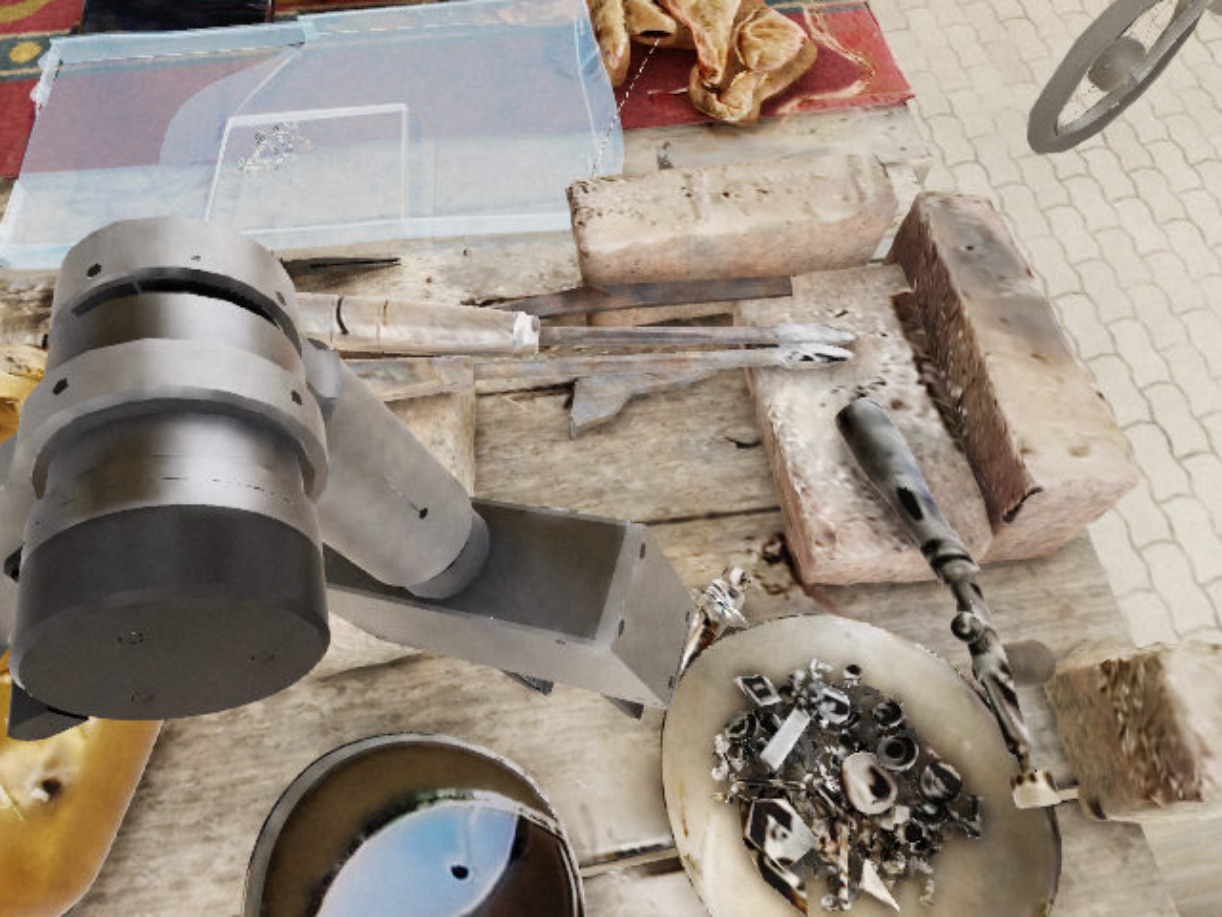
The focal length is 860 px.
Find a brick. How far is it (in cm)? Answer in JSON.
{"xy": [1075, 461], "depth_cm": 46.4}
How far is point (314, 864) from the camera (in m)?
0.43
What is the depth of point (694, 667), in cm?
49.1
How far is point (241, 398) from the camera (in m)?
0.16
